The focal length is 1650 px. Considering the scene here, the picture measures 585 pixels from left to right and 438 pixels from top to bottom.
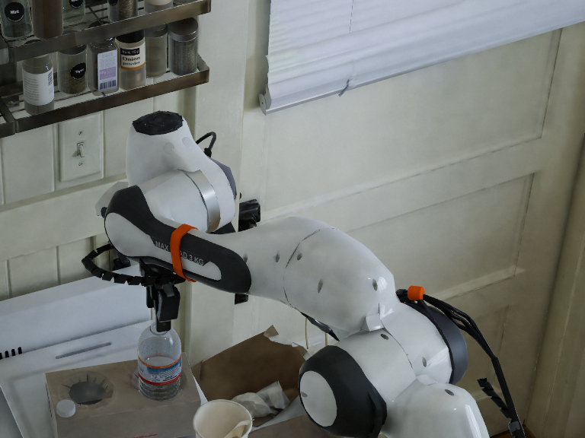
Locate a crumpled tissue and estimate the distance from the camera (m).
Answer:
(272, 391), 2.849 m

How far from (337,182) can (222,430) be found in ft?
2.475

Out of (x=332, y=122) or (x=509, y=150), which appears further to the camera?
(x=509, y=150)

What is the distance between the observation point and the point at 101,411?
2.436m

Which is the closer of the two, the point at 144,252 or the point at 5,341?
the point at 144,252

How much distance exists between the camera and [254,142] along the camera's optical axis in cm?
289.0

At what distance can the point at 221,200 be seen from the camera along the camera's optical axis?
2.156 metres

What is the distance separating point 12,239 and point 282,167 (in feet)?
1.947

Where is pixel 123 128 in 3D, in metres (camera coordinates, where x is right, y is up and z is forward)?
(-0.264, 0.141, 2.570)

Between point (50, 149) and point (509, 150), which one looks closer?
point (50, 149)

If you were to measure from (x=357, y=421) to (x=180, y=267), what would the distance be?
0.332 metres

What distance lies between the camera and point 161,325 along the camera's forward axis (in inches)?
93.90

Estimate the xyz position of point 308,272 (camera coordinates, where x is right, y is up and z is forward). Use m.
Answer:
(0.019, -0.063, 1.942)

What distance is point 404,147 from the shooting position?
3101mm

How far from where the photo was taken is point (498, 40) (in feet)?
9.751

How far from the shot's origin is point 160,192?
212.1cm

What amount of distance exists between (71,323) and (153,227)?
64.0 centimetres

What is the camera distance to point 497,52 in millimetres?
3066
